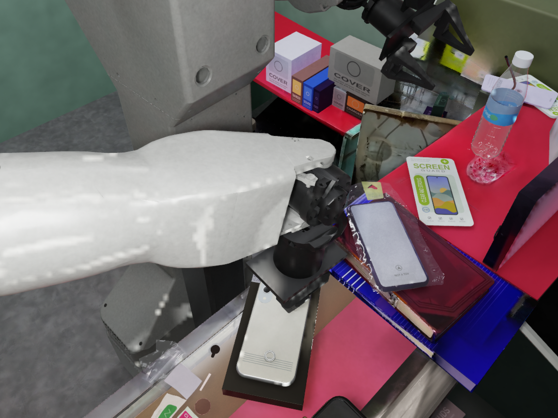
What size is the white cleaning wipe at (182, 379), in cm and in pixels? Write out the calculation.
Actual size ≈ 4.0 cm
Edges: (171, 371), (195, 390)
Size in the image = √((195 − 171)² + (390 − 371)²) = 31 px
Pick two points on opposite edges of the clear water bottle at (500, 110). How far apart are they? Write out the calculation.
Actual size ≈ 5.5 cm
Edges: (485, 104), (516, 117)
Size in the image = √((516 − 485)² + (117 − 104)²) = 34 px
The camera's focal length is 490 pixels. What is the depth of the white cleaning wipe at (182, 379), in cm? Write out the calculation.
Depth = focal length × actual size / size in the image = 490 × 4.0 / 31 = 63.2 cm
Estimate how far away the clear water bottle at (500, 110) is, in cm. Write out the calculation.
Depth = focal length × actual size / size in the image = 490 × 5.5 / 34 = 79.3 cm
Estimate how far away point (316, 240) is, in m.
0.498
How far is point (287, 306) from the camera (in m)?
0.545
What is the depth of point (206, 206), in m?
0.378
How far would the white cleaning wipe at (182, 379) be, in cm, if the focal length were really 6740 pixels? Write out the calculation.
Depth = focal length × actual size / size in the image = 6740 × 4.0 / 31 = 869.7 cm
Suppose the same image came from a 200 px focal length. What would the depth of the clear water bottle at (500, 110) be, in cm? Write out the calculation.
Depth = focal length × actual size / size in the image = 200 × 5.5 / 34 = 32.4 cm
